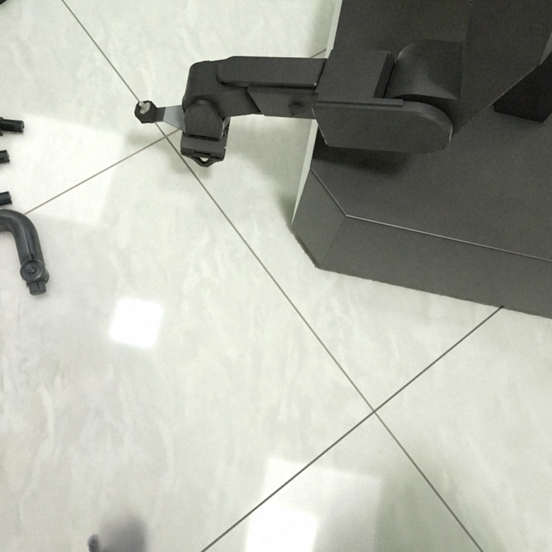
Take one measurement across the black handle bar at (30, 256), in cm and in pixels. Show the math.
Real size ≈ 14.9 cm
Edges: (8, 209), (46, 291)
Apparent size = √((46 - 8)² + (291 - 209)²) = 90 px
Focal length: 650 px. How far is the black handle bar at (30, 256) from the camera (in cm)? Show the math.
Distance from the camera = focal length × real size / apparent size = 650 × 14.9 / 90 = 107.6 cm
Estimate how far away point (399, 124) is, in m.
0.762
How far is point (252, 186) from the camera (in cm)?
115.5
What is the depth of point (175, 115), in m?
0.978
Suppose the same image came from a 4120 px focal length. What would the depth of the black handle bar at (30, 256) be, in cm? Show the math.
Distance from the camera = focal length × real size / apparent size = 4120 × 14.9 / 90 = 682.1 cm
